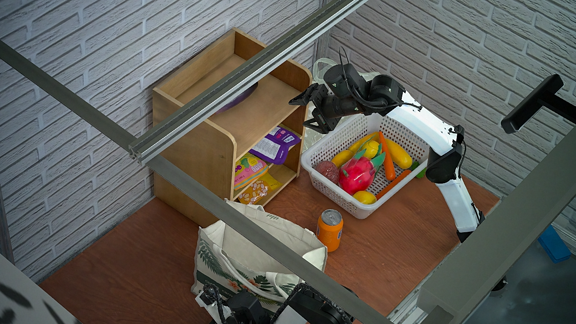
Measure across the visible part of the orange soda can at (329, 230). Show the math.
Actual size ≈ 6.5 cm
Edges: (316, 228), (341, 232)
Size in pixels = sqrt((341 - 316)^2 + (232 - 228)^2) = 25 px
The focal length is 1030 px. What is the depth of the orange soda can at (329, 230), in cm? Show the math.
Depth = focal length * actual size / size in pixels = 1030 * 6.5 / 25 = 267.8 cm
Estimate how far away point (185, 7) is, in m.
2.50
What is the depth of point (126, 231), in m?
2.76
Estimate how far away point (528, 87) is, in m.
2.72
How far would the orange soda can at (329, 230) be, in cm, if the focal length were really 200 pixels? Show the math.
Depth = focal length * actual size / size in pixels = 200 * 6.5 / 25 = 52.0 cm
